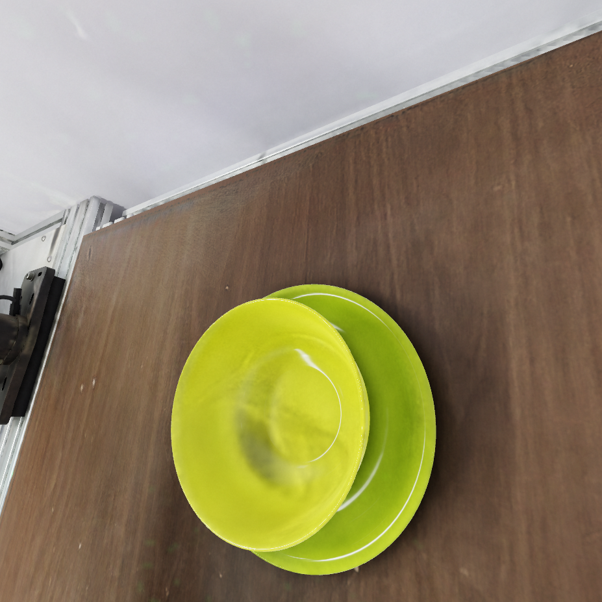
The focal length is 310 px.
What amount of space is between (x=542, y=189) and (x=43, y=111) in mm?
451

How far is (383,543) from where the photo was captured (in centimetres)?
13.3

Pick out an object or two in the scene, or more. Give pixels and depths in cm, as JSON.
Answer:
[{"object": "yellow-green bowl", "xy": [247, 472], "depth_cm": 17.4}]

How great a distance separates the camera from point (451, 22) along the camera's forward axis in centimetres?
24.0

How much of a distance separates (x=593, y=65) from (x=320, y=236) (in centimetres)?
16.6

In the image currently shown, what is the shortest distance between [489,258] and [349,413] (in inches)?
4.29

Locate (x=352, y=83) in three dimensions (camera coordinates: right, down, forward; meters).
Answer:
(0.045, -0.191, 0.286)

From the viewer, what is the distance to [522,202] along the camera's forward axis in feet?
0.551

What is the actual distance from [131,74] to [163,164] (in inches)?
4.50

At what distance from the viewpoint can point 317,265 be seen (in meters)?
0.220

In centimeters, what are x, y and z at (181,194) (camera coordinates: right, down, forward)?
(-16.7, -14.7, 43.6)

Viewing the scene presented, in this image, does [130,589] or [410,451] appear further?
[130,589]

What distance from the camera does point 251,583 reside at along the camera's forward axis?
173mm

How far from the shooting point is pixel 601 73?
0.556ft

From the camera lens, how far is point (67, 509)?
0.276 meters

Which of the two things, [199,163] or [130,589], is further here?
[199,163]

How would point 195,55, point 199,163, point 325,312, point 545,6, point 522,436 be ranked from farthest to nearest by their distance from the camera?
1. point 199,163
2. point 195,55
3. point 545,6
4. point 325,312
5. point 522,436

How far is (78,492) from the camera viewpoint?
276mm
